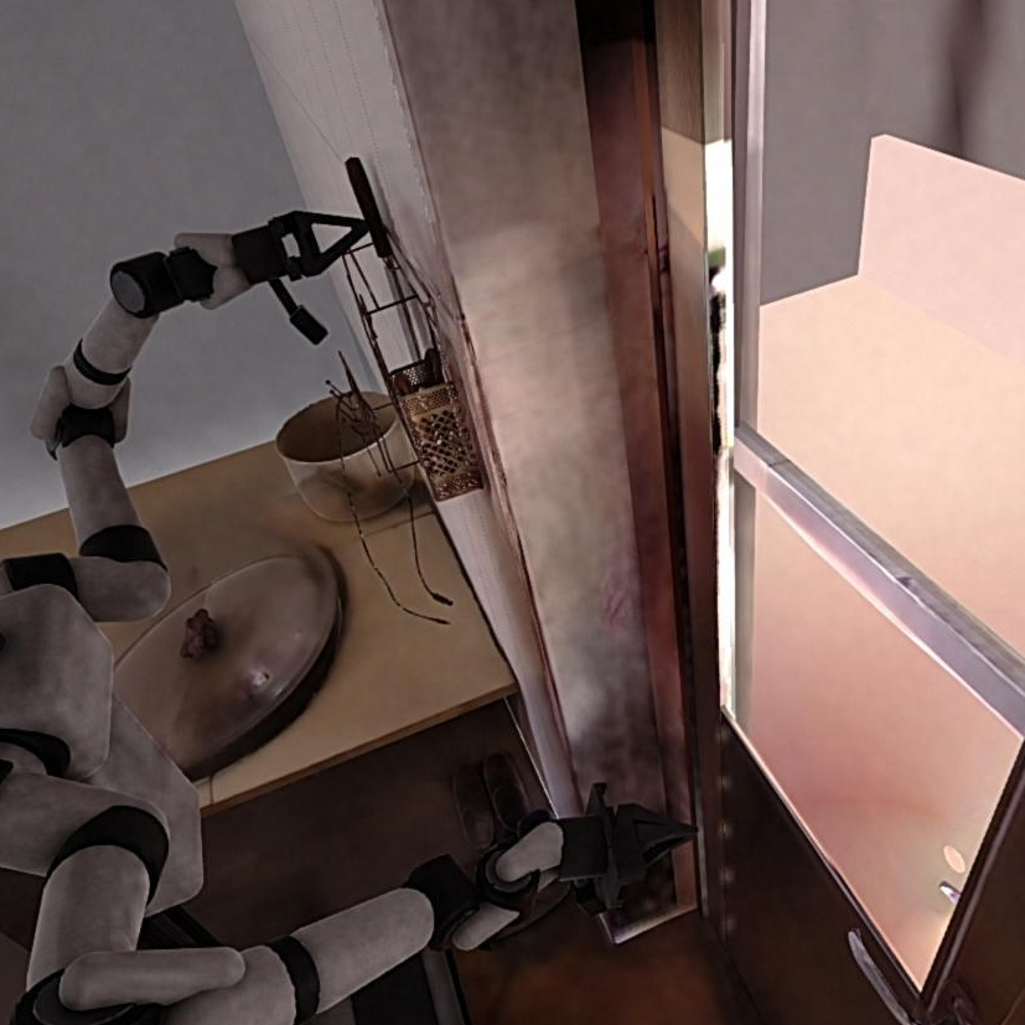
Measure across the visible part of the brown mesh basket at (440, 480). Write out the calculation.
Real span ~ 15.8 cm
Edges: (415, 362), (460, 495)
Span in pixels = sqrt((460 - 415)**2 + (495 - 362)**2) = 140 px
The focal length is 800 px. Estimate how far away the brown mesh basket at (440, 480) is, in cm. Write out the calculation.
Depth = focal length * real span / span in pixels = 800 * 15.8 / 140 = 90.3 cm
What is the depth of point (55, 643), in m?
0.803
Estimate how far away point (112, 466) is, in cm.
108.0
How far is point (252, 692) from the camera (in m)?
1.588
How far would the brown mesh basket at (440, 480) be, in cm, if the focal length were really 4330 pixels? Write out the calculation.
Depth = focal length * real span / span in pixels = 4330 * 15.8 / 140 = 488.7 cm
